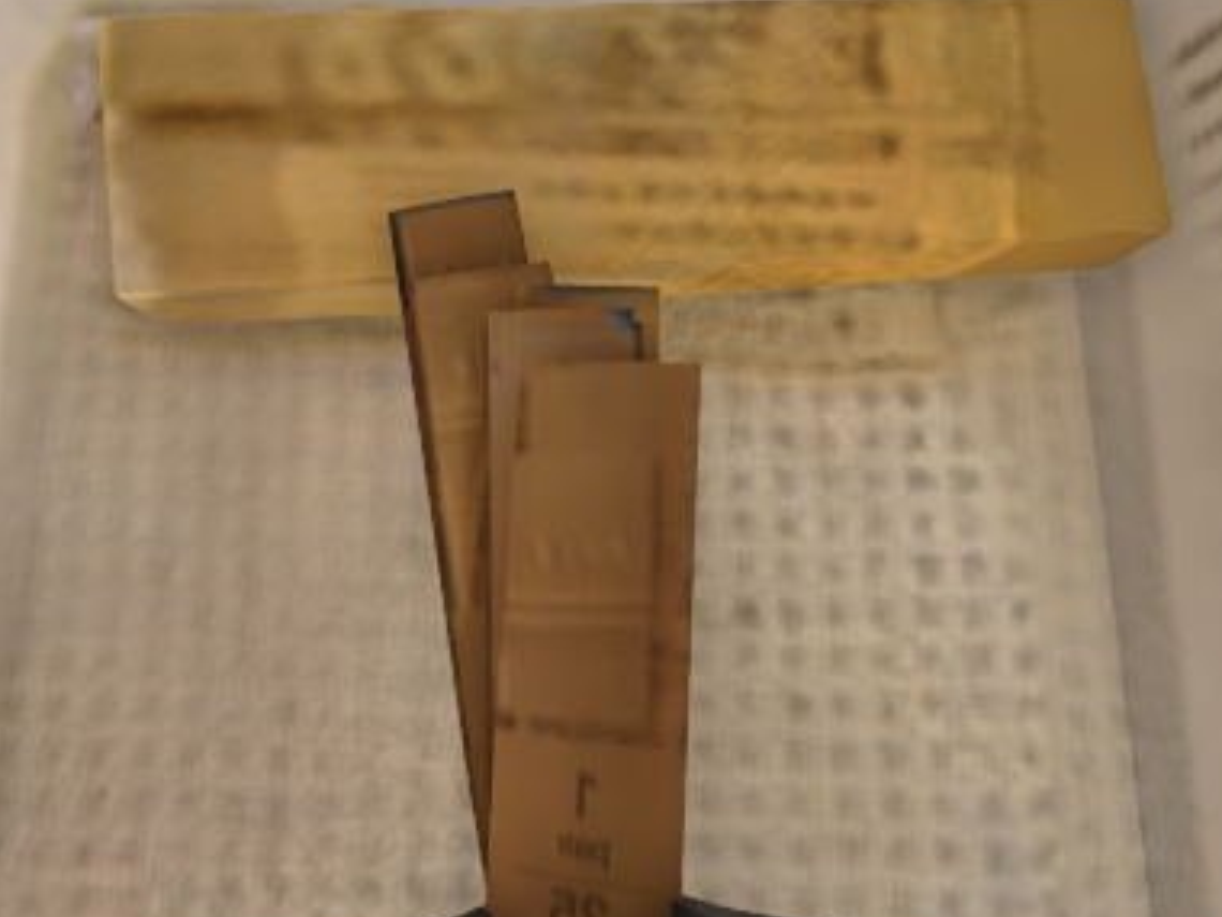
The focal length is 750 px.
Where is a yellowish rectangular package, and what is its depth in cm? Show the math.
Location: (422, 107)
Edges: (106, 174), (1151, 108)
Span in pixels = √((1151 - 106)² + (174 - 108)²) = 1047 px
Real span ≈ 26.7 cm
Depth = focal length × real span / span in pixels = 750 × 26.7 / 1047 = 19.1 cm
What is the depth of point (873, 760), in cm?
19.2
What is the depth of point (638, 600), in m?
0.138
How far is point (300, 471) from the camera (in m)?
0.208
